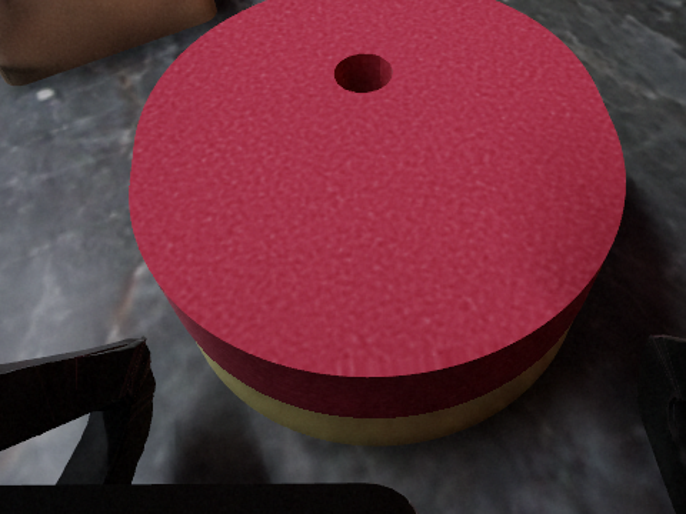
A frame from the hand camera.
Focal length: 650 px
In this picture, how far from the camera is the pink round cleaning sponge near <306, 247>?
Depth: 116mm.
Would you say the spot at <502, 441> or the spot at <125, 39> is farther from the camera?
The spot at <125, 39> lies farther out.
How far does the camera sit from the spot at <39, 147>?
It's 186mm away.
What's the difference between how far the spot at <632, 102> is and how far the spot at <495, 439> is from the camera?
The spot at <632, 102> sits 49mm further back.
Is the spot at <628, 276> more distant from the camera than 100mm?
Yes
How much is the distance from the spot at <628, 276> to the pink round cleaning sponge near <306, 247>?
81mm
